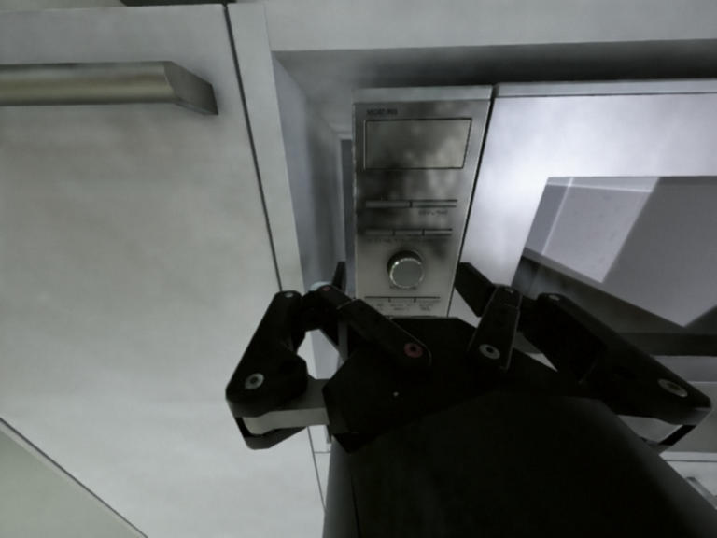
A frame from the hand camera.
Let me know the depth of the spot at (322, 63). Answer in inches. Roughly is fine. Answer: Roughly 5 inches.
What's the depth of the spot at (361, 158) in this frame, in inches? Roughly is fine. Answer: Roughly 6 inches.
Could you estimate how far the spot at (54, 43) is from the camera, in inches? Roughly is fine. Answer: Roughly 4 inches.
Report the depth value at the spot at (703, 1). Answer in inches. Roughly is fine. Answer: Roughly 4 inches.
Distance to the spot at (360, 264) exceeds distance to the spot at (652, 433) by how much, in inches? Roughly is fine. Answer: Roughly 5 inches.
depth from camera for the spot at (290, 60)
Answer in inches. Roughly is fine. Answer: Roughly 5 inches.
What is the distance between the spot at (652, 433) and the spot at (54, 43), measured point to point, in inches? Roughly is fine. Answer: Roughly 12 inches.
